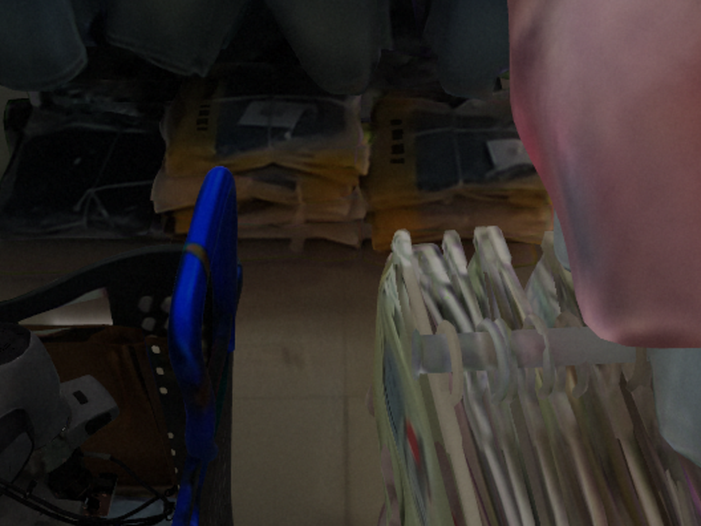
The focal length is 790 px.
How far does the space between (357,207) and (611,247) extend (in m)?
1.47

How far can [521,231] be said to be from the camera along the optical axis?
66.69 inches

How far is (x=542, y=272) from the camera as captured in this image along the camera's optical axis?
558 millimetres

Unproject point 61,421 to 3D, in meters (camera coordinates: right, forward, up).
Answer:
(-0.307, 0.866, -0.168)

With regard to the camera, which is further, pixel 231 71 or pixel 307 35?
pixel 231 71

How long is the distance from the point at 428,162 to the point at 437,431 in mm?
1268

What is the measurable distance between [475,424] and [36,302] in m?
0.73

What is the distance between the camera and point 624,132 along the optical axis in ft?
0.77

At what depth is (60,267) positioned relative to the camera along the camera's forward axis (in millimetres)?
1716

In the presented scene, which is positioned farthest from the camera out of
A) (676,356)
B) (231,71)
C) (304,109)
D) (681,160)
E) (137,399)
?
(231,71)

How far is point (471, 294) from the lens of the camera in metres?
0.49

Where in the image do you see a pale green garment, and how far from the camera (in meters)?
[404, 400], 0.496 meters

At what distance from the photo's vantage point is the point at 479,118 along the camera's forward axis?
1807 mm

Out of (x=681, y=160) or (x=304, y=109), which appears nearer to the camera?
(x=681, y=160)

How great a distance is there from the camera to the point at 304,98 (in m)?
1.71

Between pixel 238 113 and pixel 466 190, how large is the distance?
0.52 metres

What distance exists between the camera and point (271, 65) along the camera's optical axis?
1.81m

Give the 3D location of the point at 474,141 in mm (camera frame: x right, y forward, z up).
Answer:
(275, 1726, 269)
